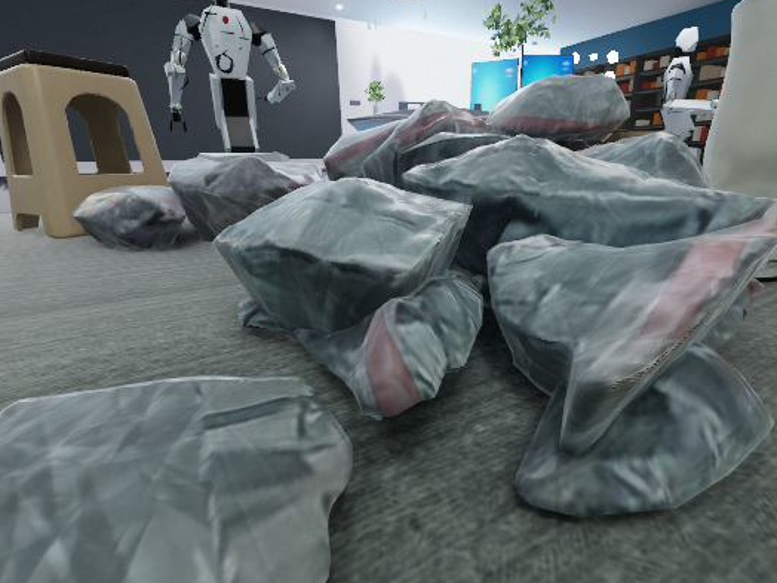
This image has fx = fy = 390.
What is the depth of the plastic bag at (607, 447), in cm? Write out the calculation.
Real size: about 15.3 cm
Endpoints: (516, 474), (762, 402)
Size in pixels = sqrt((762 - 516)^2 + (474 - 402)^2) = 256 px
Distance from the camera = focal length * real size / size in pixels = 390 * 15.3 / 256 = 23.3 cm
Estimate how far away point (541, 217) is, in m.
0.40
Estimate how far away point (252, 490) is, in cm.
20.1
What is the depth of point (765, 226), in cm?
30.4
